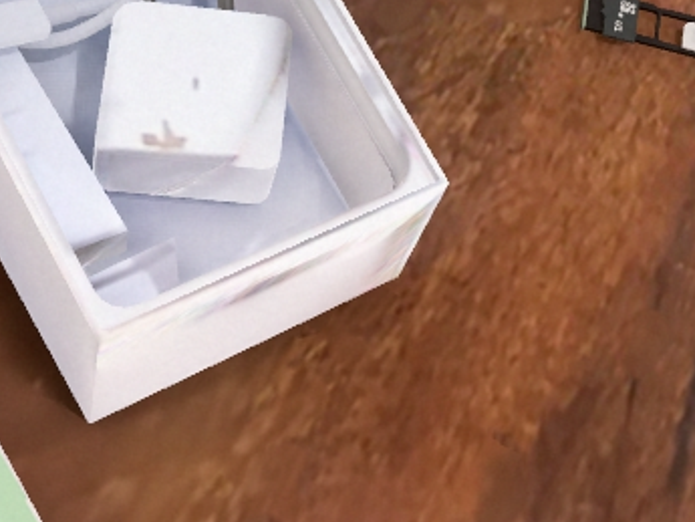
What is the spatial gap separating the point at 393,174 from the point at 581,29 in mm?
105

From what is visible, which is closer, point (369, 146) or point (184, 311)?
point (184, 311)

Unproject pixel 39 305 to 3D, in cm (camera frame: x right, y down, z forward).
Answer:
(-7.4, 1.1, 36.5)

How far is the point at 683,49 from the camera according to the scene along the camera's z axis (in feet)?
1.460

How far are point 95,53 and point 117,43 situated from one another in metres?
0.026

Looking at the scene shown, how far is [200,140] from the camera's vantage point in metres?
0.366

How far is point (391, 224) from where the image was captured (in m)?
0.358

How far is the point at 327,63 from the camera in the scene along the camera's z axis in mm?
375

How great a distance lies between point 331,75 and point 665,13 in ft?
0.408

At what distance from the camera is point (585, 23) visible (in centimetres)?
44.2

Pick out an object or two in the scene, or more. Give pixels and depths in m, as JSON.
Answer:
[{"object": "white charging cable", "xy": [11, 23], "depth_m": 0.370}, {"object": "white charger plug", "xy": [214, 89], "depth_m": 0.373}]

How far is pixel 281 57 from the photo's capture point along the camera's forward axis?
1.248ft

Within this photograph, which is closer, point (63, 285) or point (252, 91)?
point (63, 285)

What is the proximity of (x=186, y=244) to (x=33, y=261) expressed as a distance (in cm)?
4.4

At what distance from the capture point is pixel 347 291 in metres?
0.387

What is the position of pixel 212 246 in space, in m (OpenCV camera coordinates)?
(-0.034, -0.003, 0.381)

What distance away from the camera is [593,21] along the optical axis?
443 millimetres
